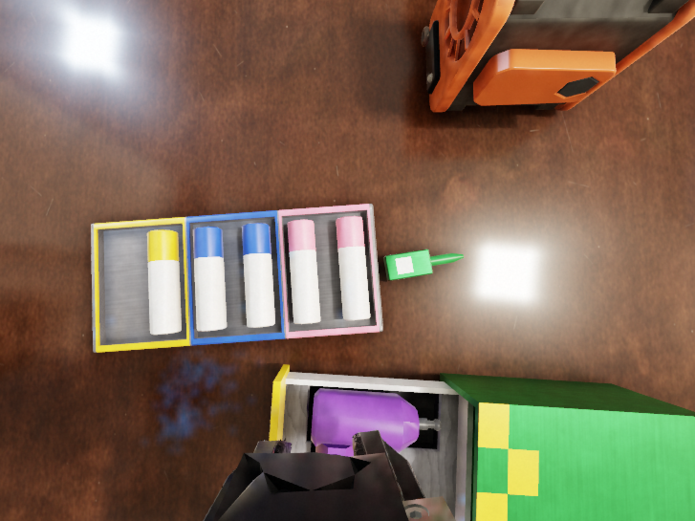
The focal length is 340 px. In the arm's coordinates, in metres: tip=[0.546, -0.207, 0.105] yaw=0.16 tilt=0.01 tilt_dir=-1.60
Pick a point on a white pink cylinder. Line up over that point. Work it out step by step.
White pink cylinder: pixel (307, 291)
Where the gripper would land: (321, 425)
Error right in the picture ≈ -0.009 m
Error up in the picture ≈ 0.070 m
Picture right, in the arm's axes = (cos(yaw), sin(yaw)) = (cos(0.16), sin(0.16)) = (0.987, 0.159)
Picture up, in the arm's axes = (-sin(yaw), cos(yaw)) = (-0.159, 0.987)
Move = error right × picture right + error up × picture up = -0.009 × (0.987, 0.159) + 0.070 × (-0.159, 0.987) = (-0.020, 0.068) m
Goal = tip + move = (0.546, -0.207) + (-0.020, 0.068) = (0.526, -0.139) m
Distance to move = √((-0.020)² + 0.068²) = 0.071 m
Already lined up (within 0.02 m)? 0.071 ≥ 0.02, so no
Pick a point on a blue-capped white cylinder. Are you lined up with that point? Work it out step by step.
Blue-capped white cylinder: pixel (214, 296)
Where the gripper would land: (321, 425)
Error right in the picture ≈ -0.064 m
Error up in the picture ≈ 0.067 m
Picture right, in the arm's axes = (cos(yaw), sin(yaw)) = (cos(0.16), sin(0.16)) = (0.987, 0.159)
Picture up, in the arm's axes = (-sin(yaw), cos(yaw)) = (-0.159, 0.987)
Move = error right × picture right + error up × picture up = -0.064 × (0.987, 0.159) + 0.067 × (-0.159, 0.987) = (-0.074, 0.056) m
Goal = tip + move = (0.546, -0.207) + (-0.074, 0.056) = (0.472, -0.151) m
Distance to move = √((-0.074)² + 0.056²) = 0.093 m
Lined up (within 0.02 m)? 0.093 ≥ 0.02, so no
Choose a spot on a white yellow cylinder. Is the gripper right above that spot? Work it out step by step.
White yellow cylinder: pixel (163, 271)
Where the gripper would land: (321, 425)
Error right in the picture ≈ -0.094 m
Error up in the picture ≈ 0.082 m
Picture right, in the arm's axes = (cos(yaw), sin(yaw)) = (cos(0.16), sin(0.16)) = (0.987, 0.159)
Picture up, in the arm's axes = (-sin(yaw), cos(yaw)) = (-0.159, 0.987)
Move = error right × picture right + error up × picture up = -0.094 × (0.987, 0.159) + 0.082 × (-0.159, 0.987) = (-0.106, 0.066) m
Goal = tip + move = (0.546, -0.207) + (-0.106, 0.066) = (0.440, -0.141) m
Distance to move = √((-0.106)² + 0.066²) = 0.125 m
Lined up (within 0.02 m)? 0.125 ≥ 0.02, so no
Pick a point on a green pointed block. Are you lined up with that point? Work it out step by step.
Green pointed block: pixel (421, 266)
Where the gripper would land: (321, 425)
Error right in the picture ≈ 0.062 m
Error up in the picture ≈ 0.086 m
Picture right, in the arm's axes = (cos(yaw), sin(yaw)) = (cos(0.16), sin(0.16)) = (0.987, 0.159)
Picture up, in the arm's axes = (-sin(yaw), cos(yaw)) = (-0.159, 0.987)
Move = error right × picture right + error up × picture up = 0.062 × (0.987, 0.159) + 0.086 × (-0.159, 0.987) = (0.048, 0.095) m
Goal = tip + move = (0.546, -0.207) + (0.048, 0.095) = (0.594, -0.112) m
Distance to move = √(0.048² + 0.095²) = 0.106 m
Lined up (within 0.02 m)? 0.106 ≥ 0.02, so no
